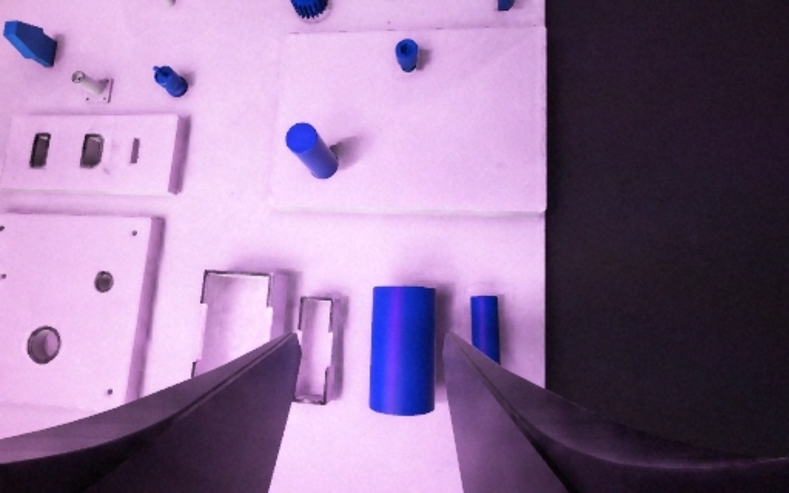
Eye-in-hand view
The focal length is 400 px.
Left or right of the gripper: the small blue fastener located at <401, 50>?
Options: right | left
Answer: right
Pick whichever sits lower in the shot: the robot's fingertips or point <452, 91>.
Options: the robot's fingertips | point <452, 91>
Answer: the robot's fingertips
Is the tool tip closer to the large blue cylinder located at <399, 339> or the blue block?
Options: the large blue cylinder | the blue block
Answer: the large blue cylinder
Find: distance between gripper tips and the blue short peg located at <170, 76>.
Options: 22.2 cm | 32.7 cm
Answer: 22.2 cm
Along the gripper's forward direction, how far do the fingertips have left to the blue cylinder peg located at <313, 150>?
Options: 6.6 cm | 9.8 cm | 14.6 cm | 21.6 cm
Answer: 9.8 cm
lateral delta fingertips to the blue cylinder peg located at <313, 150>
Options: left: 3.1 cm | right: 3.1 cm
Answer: left: 3.1 cm
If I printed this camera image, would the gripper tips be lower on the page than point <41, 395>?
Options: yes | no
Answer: no
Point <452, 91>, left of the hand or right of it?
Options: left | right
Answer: right
